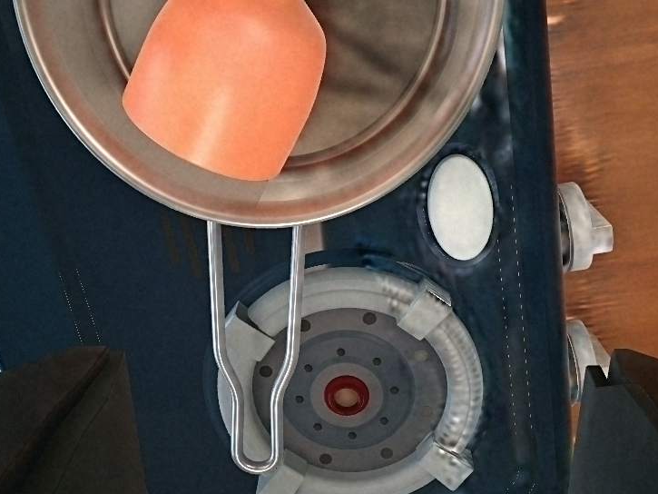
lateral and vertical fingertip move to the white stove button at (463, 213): 1.3 in to the right, 0.0 in up
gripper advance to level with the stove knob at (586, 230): 4.9 in
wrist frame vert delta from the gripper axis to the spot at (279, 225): 0.3 in up
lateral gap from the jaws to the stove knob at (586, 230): 2.9 in to the right
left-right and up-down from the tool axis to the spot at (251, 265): 1.0 in to the left, 0.7 in down
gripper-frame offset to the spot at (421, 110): 0.7 in to the right, 1.2 in up, 3.7 in forward
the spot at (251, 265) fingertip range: 4.8 in
